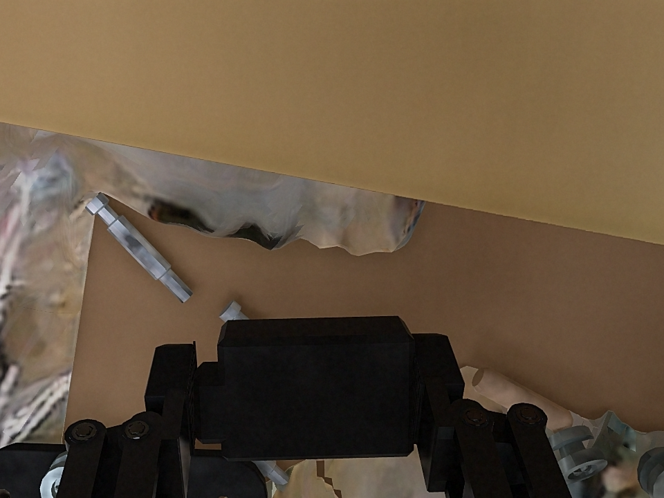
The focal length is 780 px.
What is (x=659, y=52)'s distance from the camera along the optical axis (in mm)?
85

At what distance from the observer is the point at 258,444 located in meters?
0.168

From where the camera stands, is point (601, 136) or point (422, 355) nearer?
point (601, 136)

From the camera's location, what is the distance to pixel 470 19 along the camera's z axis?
83mm

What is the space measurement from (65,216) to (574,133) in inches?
6.38

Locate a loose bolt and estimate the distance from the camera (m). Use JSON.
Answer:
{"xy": [153, 265], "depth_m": 0.216}

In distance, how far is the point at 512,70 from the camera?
0.280 ft

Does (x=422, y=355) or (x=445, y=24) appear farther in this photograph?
(x=422, y=355)

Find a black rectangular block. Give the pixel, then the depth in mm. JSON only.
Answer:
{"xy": [310, 389], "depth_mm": 166}

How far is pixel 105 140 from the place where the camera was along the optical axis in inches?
3.51

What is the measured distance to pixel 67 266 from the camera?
219mm

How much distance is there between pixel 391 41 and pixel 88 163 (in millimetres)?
137

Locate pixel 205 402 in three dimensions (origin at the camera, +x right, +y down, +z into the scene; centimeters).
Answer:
(-2.7, 3.3, 16.5)

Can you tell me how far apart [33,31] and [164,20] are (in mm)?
14

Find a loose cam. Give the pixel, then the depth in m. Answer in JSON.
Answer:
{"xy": [570, 444], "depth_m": 0.223}

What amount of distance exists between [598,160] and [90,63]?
0.058 meters

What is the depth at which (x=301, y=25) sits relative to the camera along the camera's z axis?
3.26 inches

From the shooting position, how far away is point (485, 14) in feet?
0.271

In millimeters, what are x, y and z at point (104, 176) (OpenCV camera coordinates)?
(-58, -19, 198)

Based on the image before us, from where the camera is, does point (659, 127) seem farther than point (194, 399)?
No
